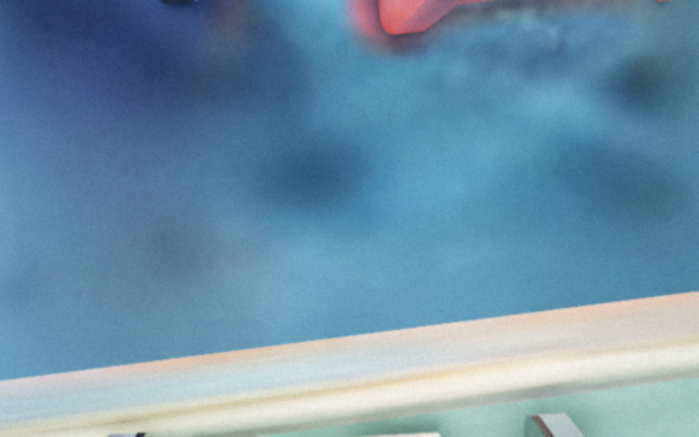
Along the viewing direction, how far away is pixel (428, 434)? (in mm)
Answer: About 149 mm from the camera.
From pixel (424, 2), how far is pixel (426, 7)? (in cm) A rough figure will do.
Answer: Roughly 2 cm.
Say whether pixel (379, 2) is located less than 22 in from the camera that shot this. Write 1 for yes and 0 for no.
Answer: 0
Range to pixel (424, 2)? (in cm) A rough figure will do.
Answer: Around 74 cm.
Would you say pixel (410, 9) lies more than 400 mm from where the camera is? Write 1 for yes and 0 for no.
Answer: 1
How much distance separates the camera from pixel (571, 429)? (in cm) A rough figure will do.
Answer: That's 14 cm.
